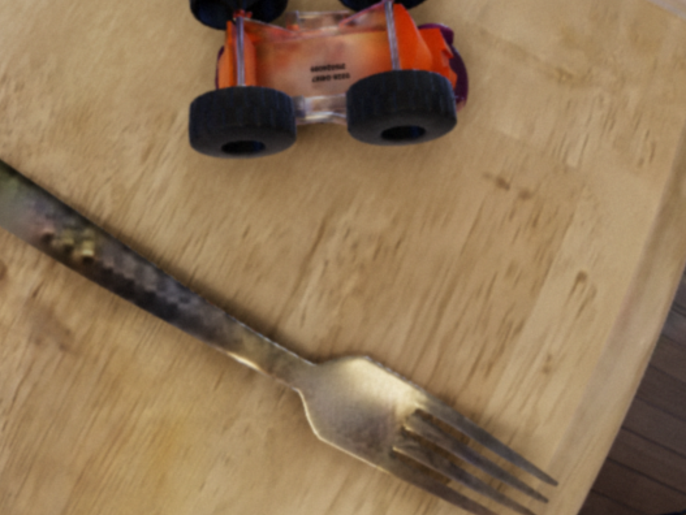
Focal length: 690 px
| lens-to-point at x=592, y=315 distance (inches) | 7.8 |
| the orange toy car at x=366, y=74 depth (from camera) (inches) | 7.4 |
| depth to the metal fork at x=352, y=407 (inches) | 7.6 |
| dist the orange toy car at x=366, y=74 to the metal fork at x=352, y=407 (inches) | 3.7 |
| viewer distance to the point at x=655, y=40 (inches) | 8.3 |
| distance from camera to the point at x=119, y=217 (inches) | 8.1 |
